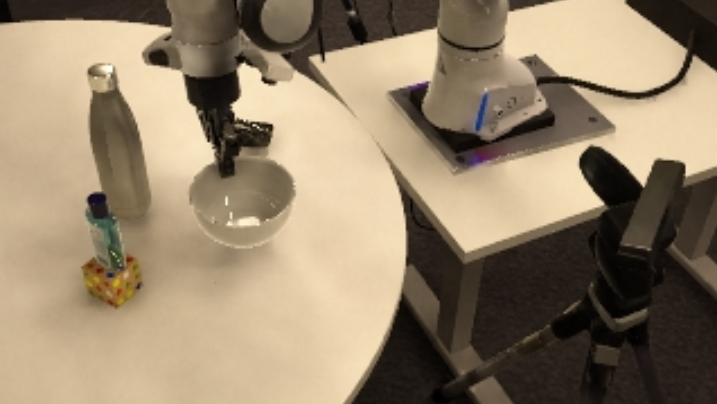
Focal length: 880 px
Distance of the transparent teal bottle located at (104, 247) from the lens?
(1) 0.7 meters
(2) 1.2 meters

2

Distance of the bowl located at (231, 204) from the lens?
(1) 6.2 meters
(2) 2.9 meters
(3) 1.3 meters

3

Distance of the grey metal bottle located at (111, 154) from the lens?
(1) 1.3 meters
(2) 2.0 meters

1

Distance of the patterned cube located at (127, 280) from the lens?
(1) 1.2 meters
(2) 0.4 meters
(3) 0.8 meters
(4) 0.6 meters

1

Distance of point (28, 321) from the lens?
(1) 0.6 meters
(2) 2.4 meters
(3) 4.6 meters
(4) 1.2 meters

4

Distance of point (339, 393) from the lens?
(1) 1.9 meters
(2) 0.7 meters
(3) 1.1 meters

3

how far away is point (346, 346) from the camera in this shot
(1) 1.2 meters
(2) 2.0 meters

1

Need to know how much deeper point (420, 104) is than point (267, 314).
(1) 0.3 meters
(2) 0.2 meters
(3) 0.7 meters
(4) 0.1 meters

1

